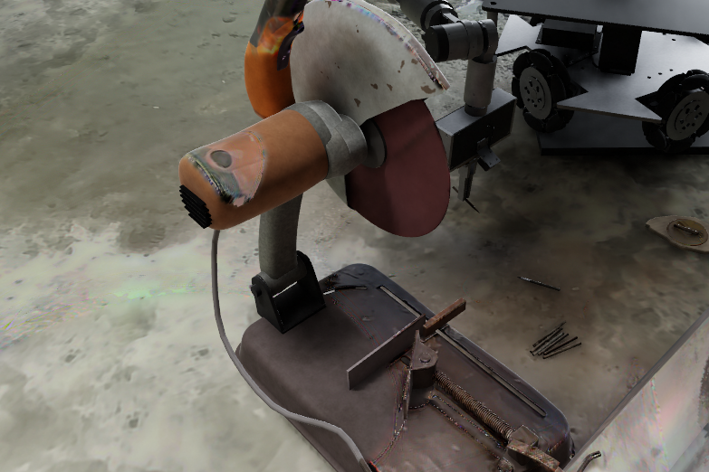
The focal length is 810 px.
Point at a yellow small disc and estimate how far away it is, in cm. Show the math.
Position in the image: (686, 238)
Edge pixels: (667, 232), (706, 232)
Size in pixels = 706 − 667 = 39 px
Real size ≈ 7.0 cm
Depth = focal length × real size / size in pixels = 810 × 7.0 / 39 = 145.4 cm
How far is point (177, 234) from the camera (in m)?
1.476
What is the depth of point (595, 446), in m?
1.014
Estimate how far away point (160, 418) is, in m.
1.162
